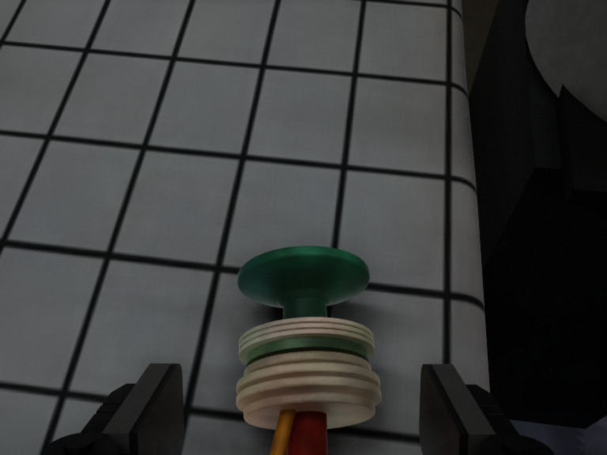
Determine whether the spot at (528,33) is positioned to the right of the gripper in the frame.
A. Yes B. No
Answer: A
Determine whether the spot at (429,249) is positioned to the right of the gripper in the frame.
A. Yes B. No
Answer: A
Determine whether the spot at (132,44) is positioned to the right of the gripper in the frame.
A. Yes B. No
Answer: B
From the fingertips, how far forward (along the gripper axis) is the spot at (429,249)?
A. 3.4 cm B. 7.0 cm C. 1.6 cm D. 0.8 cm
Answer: B
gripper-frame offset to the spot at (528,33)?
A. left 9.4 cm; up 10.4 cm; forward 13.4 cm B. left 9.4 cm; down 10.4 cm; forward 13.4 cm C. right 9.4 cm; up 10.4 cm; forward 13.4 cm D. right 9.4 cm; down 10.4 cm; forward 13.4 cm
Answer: C
